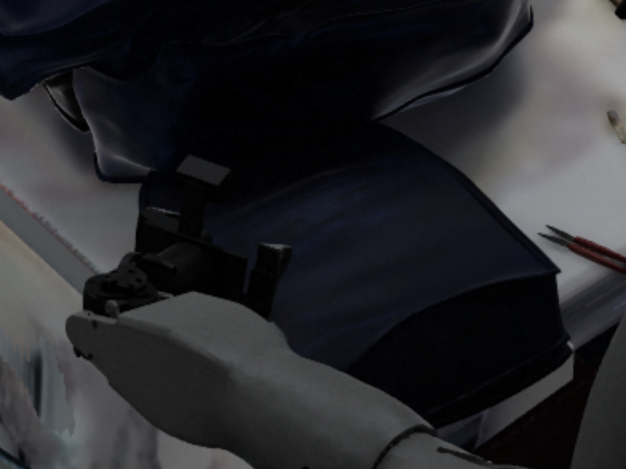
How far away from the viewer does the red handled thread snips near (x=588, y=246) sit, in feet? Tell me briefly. Approximately 8.4 ft.
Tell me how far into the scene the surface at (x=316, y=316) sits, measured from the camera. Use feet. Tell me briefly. About 7.8 ft.
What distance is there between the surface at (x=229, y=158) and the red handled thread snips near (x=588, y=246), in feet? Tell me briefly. Best guess: 1.2 ft.
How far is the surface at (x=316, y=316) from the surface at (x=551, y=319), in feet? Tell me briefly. 0.7 ft or so.
